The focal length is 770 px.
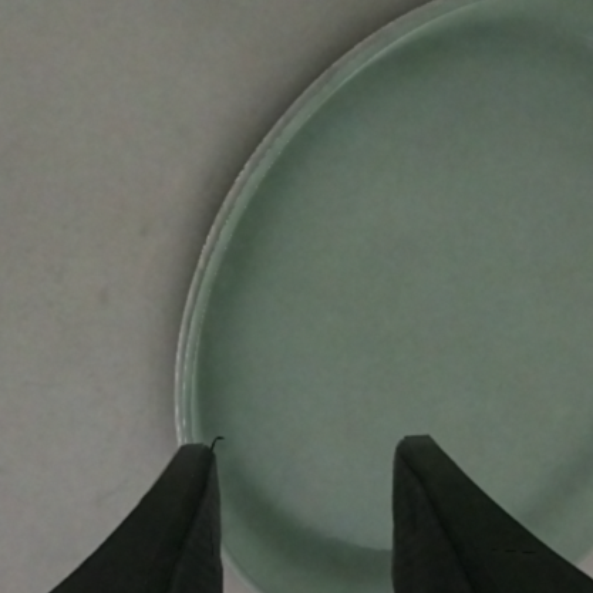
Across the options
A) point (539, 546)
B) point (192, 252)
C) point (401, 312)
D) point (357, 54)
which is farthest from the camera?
point (401, 312)

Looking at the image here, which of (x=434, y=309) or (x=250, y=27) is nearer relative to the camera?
(x=250, y=27)

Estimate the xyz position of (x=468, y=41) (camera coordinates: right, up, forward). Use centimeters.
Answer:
(4.2, 6.2, 19.3)

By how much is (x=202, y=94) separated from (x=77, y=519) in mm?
112

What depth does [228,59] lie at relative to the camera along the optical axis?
0.178m

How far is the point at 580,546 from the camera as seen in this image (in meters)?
0.255

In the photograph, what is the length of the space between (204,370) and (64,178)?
5.6 cm

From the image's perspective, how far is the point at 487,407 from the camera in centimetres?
23.7

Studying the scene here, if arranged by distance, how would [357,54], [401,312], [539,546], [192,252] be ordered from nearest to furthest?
[539,546] < [357,54] < [192,252] < [401,312]

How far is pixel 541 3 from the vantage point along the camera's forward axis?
7.33 inches

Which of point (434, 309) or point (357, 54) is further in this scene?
point (434, 309)

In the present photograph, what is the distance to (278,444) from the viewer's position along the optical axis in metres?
0.207

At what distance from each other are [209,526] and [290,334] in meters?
0.101

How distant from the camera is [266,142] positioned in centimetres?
16.3

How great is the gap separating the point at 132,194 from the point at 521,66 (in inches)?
4.13

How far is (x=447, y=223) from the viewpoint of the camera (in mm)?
208

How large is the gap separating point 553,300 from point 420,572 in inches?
6.07

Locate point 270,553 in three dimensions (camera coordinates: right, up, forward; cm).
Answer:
(-0.7, -7.2, 21.2)

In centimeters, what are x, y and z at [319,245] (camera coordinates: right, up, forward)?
(0.6, 1.3, 19.3)

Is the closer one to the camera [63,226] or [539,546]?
[539,546]

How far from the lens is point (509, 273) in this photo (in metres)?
0.223

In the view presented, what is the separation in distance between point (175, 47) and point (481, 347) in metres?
0.120

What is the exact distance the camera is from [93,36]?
0.163 meters
